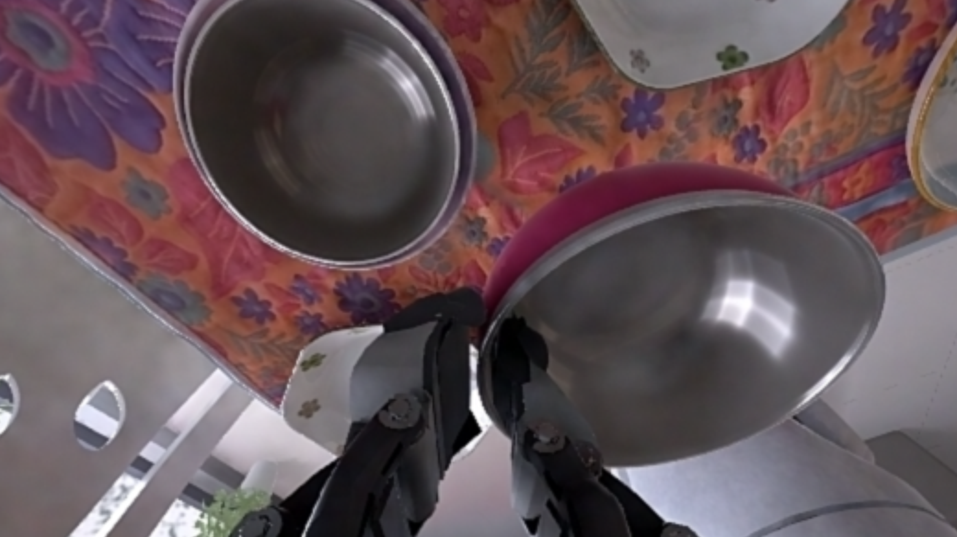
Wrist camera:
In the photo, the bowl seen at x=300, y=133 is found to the left of the gripper.
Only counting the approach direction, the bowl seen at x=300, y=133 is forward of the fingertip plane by 13 centimeters.
